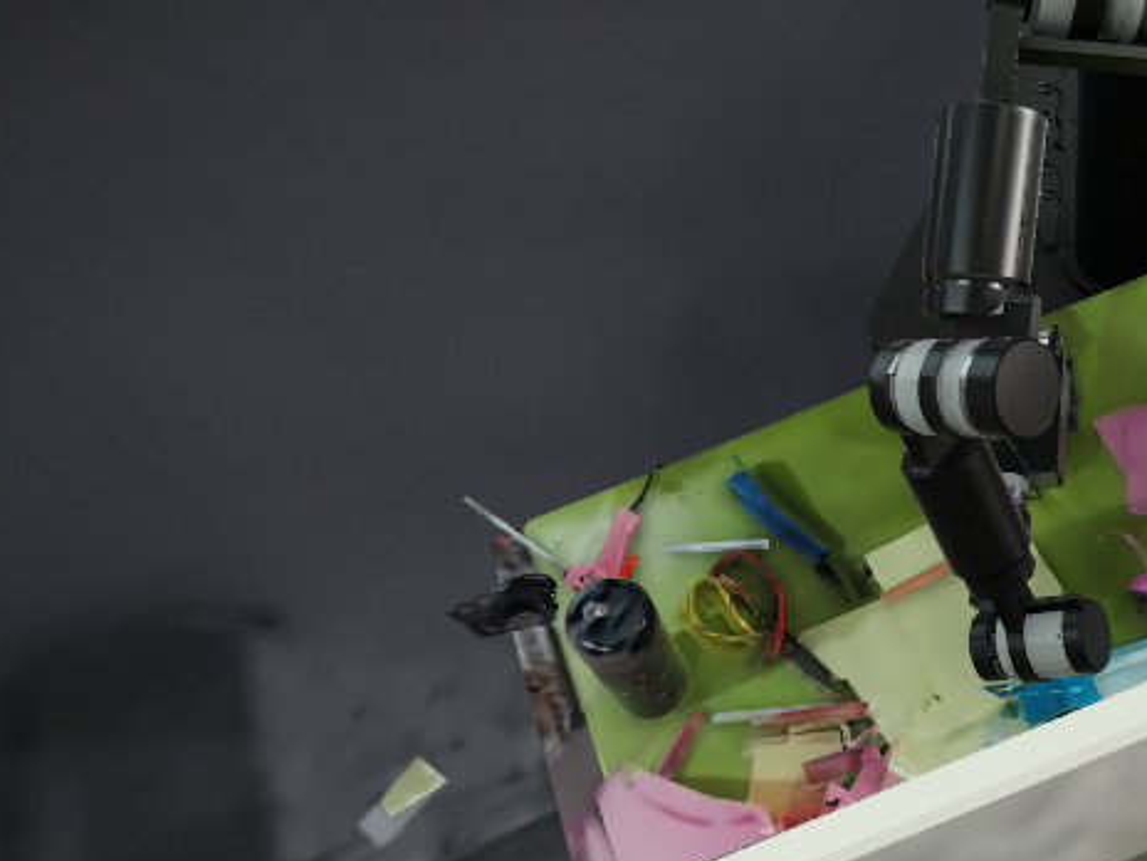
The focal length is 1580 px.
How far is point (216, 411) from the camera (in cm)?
281.0
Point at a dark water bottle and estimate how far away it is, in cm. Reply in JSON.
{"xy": [636, 674], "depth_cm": 144.3}
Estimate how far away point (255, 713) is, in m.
2.537
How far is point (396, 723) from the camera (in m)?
2.488
